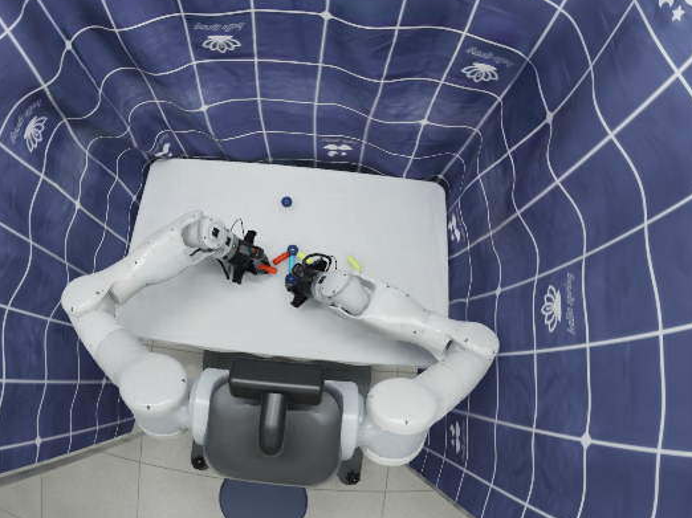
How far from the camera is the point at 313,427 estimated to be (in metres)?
0.512

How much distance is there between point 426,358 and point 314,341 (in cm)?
33.2

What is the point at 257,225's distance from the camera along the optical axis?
114.8 cm

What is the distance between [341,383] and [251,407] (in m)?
0.154

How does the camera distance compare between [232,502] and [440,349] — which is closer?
[440,349]

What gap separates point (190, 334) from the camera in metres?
1.032

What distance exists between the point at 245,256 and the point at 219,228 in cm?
12.1

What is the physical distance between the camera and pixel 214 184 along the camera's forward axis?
3.833 ft

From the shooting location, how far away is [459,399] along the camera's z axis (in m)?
0.671

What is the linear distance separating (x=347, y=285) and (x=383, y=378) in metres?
1.091

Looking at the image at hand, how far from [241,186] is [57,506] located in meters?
1.960

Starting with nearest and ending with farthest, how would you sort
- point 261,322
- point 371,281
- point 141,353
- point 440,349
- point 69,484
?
point 141,353 → point 440,349 → point 371,281 → point 261,322 → point 69,484

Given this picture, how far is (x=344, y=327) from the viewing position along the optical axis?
3.598 feet

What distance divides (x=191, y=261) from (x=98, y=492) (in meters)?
1.590

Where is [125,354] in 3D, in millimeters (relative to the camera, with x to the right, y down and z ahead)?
(-370, 165, 567)

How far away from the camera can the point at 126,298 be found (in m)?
0.730

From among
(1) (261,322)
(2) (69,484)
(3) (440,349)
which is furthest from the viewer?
(2) (69,484)

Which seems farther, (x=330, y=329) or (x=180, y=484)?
(x=180, y=484)

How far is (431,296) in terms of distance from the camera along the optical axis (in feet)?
3.795

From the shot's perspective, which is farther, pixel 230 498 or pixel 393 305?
pixel 230 498

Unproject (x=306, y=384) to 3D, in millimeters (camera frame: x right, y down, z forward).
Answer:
(-46, 157, 463)

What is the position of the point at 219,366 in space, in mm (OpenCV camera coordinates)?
(-569, 494, 1654)

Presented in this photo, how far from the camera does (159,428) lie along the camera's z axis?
0.530m
